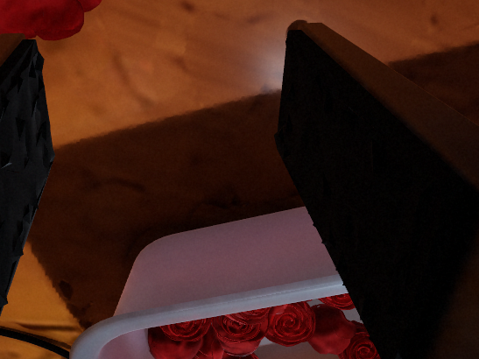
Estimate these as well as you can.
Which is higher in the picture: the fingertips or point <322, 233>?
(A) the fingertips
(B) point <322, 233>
(A) the fingertips

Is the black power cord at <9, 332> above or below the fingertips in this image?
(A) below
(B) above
(A) below

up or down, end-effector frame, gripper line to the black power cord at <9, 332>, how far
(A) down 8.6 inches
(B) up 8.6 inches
(A) down 8.6 inches

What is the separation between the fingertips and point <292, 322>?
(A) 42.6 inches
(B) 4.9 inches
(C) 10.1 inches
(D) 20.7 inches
(C) 10.1 inches

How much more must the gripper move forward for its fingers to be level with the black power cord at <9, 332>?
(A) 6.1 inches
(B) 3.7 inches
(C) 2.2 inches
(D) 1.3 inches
(A) 6.1 inches

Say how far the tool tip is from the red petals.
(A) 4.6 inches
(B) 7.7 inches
(A) 4.6 inches

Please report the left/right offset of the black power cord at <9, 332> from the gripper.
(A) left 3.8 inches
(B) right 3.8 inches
(A) left 3.8 inches

